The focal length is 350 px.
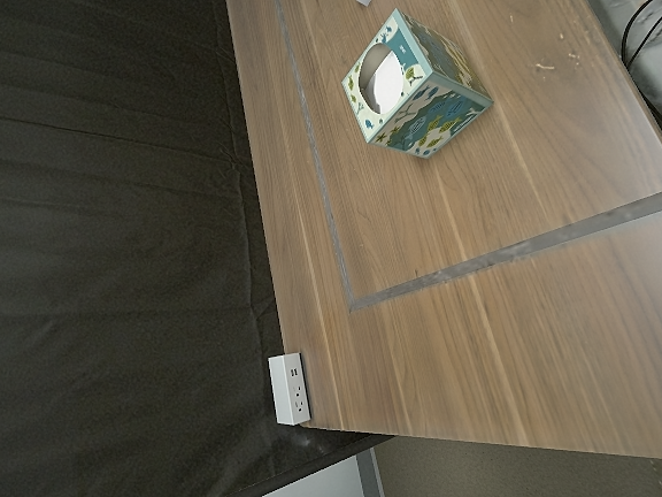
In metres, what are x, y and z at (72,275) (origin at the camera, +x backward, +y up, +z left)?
(-0.628, -0.051, 0.484)

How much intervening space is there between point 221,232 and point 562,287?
27.25 inches

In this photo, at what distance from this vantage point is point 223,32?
111.6cm

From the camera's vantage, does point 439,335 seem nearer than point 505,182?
No

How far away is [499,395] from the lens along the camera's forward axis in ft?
1.48

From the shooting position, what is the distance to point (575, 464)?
1142 mm

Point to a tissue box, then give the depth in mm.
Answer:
(431, 74), 382 mm

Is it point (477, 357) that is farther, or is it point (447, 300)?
point (447, 300)

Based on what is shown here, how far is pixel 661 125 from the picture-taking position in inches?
39.72

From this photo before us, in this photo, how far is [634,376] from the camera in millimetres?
353

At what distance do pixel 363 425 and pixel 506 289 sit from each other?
36.0 cm

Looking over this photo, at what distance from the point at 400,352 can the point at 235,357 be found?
0.39 meters

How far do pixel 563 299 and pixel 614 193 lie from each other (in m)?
0.12

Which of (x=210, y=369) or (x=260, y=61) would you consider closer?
(x=210, y=369)

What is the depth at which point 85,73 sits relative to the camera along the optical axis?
2.556ft

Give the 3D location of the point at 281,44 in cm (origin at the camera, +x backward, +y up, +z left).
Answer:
(-87.7, 51.4, 12.8)

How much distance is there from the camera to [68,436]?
1.803ft

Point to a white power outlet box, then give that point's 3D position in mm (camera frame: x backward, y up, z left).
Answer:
(294, 395), at (-743, -312, 79)

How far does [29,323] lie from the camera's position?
0.56 m
